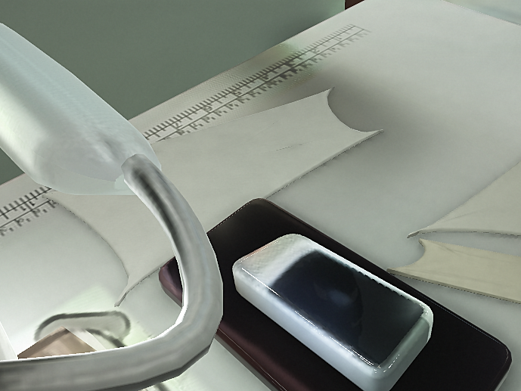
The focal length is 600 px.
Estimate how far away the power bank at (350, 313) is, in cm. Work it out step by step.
Physical span ≈ 8.1 cm
Edge pixels: (263, 245), (412, 361)
Span in pixels = √((412 - 263)² + (361 - 245)²) = 189 px
Distance from the camera = focal length × physical span / span in pixels = 600 × 8.1 / 189 = 25.7 cm
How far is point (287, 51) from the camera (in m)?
0.45
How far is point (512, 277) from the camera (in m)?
0.28
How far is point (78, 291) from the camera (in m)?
0.29
